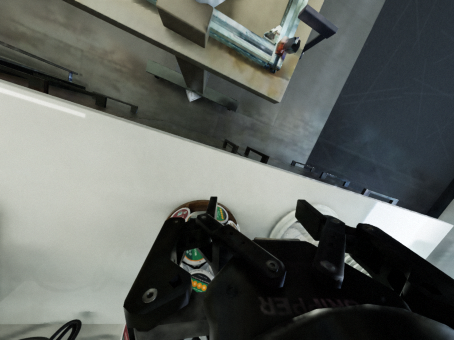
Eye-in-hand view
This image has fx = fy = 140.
To grasp point (121, 231), the jaws have to slide left.
For the arm to point straight at point (121, 231), its up/down shift in the gripper's own frame is 15.4 cm down.
For the fingertips to be even with point (68, 178), the arm must advance 12.9 cm.
The gap between the jaw tips and point (285, 46) is about 40.4 cm.
